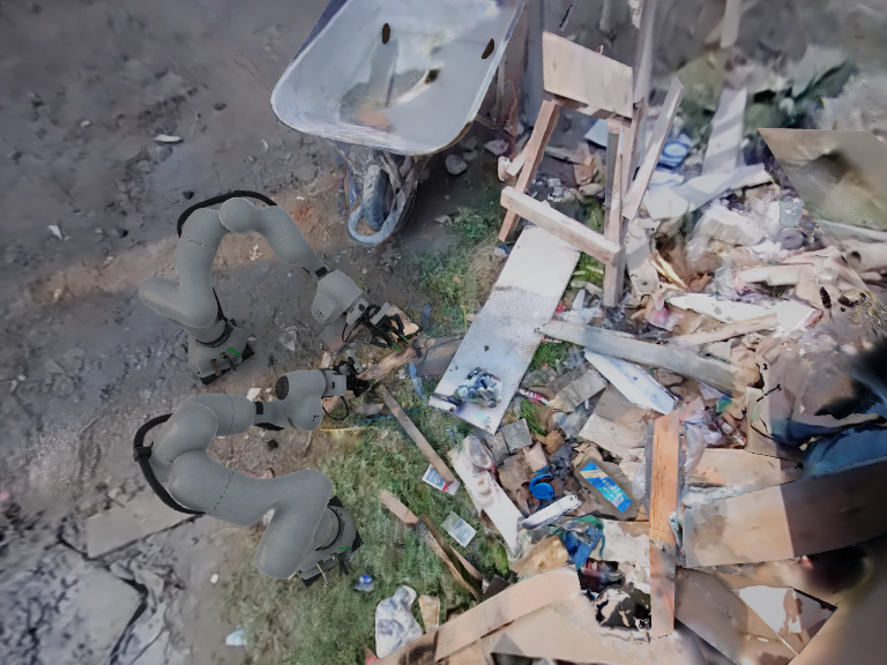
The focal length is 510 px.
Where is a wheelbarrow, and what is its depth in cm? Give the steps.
Pixel: (378, 72)
Opposite edges: (323, 10), (458, 140)
Apparent span = sqrt((458 - 323)**2 + (140 - 10)**2) = 187 px
Actual span ~ 66.8 cm
Distance from the camera = focal length * actual span / apparent span = 510 * 66.8 / 187 = 182.2 cm
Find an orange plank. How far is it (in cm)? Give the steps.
Pixel: (660, 533)
Opposite edges: (659, 637), (665, 414)
Apparent span = sqrt((665 - 659)**2 + (637 - 414)**2) = 223 px
Actual span ~ 50.2 cm
Distance from the camera = focal length * actual span / apparent span = 510 * 50.2 / 223 = 114.8 cm
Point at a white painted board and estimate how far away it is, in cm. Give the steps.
Pixel: (492, 338)
Opposite edges: (478, 311), (538, 341)
Apparent span = sqrt((538 - 478)**2 + (341 - 311)**2) = 67 px
Actual span ~ 23.6 cm
Distance from the camera = focal length * actual span / apparent span = 510 * 23.6 / 67 = 179.6 cm
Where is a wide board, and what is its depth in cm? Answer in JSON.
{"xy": [767, 529], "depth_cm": 109.1}
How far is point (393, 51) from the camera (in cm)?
192.1
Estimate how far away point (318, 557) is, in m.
1.43
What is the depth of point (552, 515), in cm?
137.7
